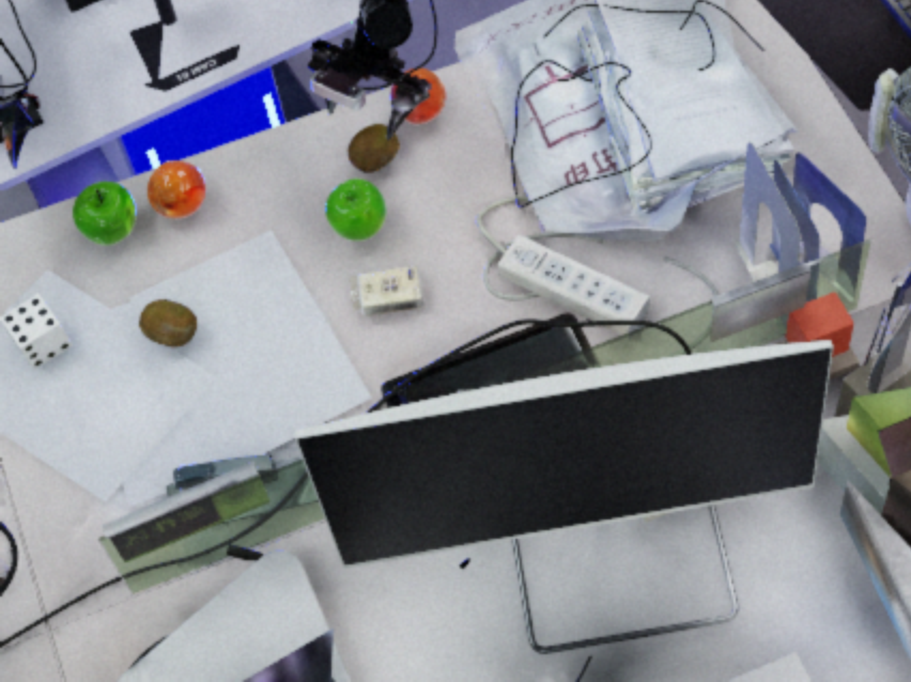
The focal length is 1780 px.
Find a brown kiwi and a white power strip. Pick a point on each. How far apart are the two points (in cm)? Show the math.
Brown kiwi: at (180, 319), depth ≈ 225.3 cm
White power strip: at (535, 276), depth ≈ 228.9 cm
Gap across the image ≈ 45.3 cm
Depth gap = 228.9 − 225.3 = 3.6 cm
Distance = √(gap across the image² + depth gap²) = √(45.3² + 3.6²) = 45.4 cm
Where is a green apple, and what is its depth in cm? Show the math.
Pixel: (353, 217)
Edges: (334, 188), (378, 231)
Apparent size = √((378 − 334)² + (231 − 188)²) = 62 px
Real size ≈ 8.1 cm
Distance = focal length × real size ÷ apparent size = 1780 × 8.1 ÷ 62 = 232.5 cm
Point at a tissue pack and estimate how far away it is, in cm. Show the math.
Pixel: (373, 293)
Edges: (351, 296), (421, 286)
Apparent size = √((421 − 351)² + (296 − 286)²) = 71 px
Real size ≈ 9.2 cm
Distance = focal length × real size ÷ apparent size = 1780 × 9.2 ÷ 71 = 230.6 cm
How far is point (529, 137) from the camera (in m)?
2.421
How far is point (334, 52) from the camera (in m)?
2.342
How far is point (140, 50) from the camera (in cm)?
256.4
